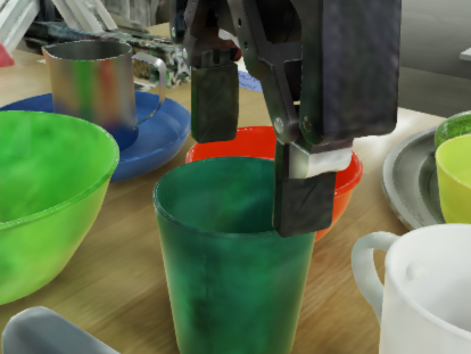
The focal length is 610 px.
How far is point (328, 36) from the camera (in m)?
0.170
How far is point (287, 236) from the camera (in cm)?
22.1
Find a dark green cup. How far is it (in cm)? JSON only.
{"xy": [215, 297], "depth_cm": 25.2}
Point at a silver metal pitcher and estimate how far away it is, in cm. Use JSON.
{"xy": [83, 76], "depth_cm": 46.9}
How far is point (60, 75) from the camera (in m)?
0.475
